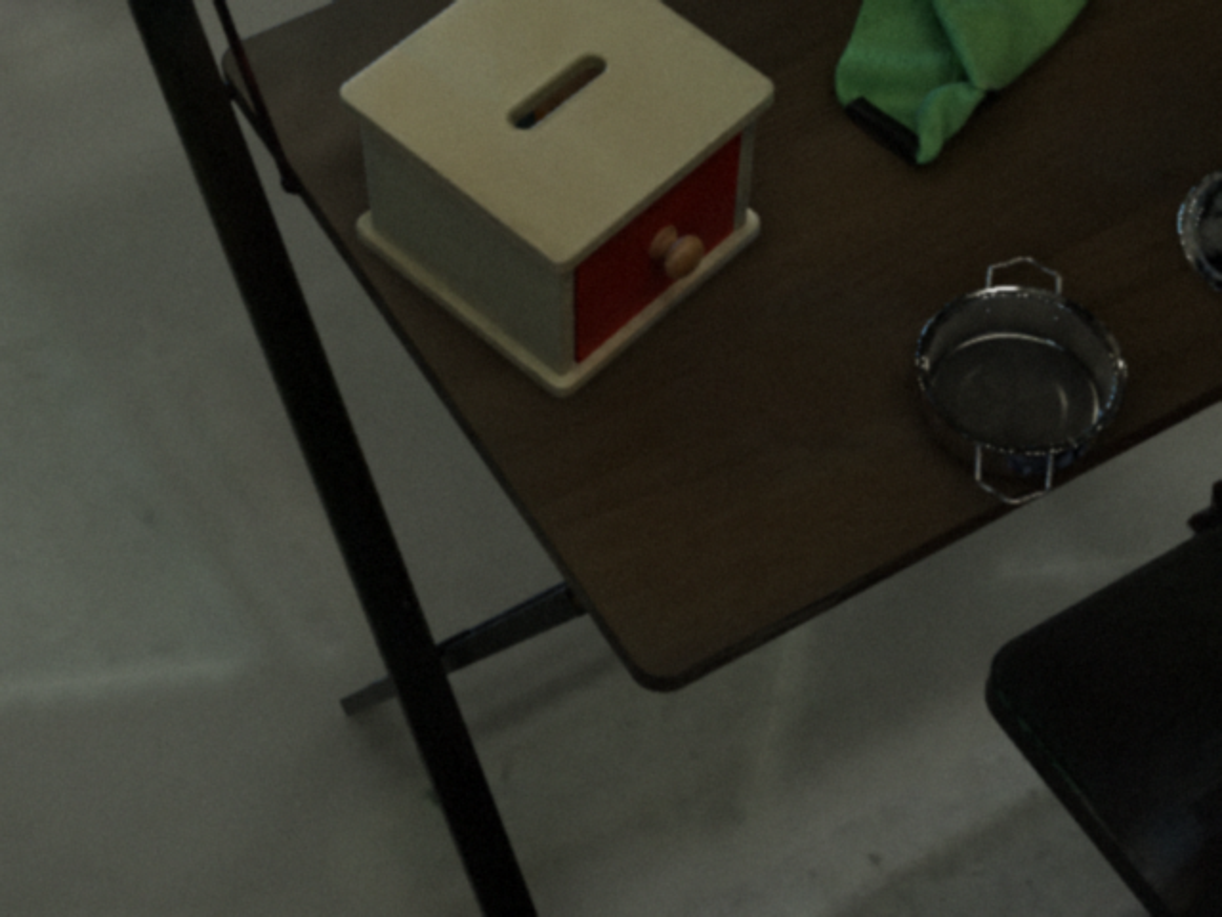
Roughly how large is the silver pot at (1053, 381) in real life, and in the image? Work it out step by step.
True span ~ 9.8 cm
Edges: (949, 302), (1084, 452)
Apparent span = sqrt((1084 - 949)**2 + (452 - 302)**2) = 202 px
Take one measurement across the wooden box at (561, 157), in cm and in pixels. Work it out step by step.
True span ~ 19.1 cm
Edges: (409, 36), (710, 276)
Apparent span = sqrt((710 - 409)**2 + (276 - 36)**2) = 385 px
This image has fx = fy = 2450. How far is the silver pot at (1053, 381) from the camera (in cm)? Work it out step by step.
Depth = focal length * true span / apparent span = 2450 * 9.8 / 202 = 118.9 cm
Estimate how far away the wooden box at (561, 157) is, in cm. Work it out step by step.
Depth = focal length * true span / apparent span = 2450 * 19.1 / 385 = 121.5 cm
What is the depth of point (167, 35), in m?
1.28
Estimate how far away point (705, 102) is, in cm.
114.7
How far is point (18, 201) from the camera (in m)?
2.15
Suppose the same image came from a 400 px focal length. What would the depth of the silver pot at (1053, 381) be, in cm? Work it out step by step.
Depth = focal length * true span / apparent span = 400 * 9.8 / 202 = 19.4 cm
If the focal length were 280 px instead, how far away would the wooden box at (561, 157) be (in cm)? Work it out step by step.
Depth = focal length * true span / apparent span = 280 * 19.1 / 385 = 13.9 cm
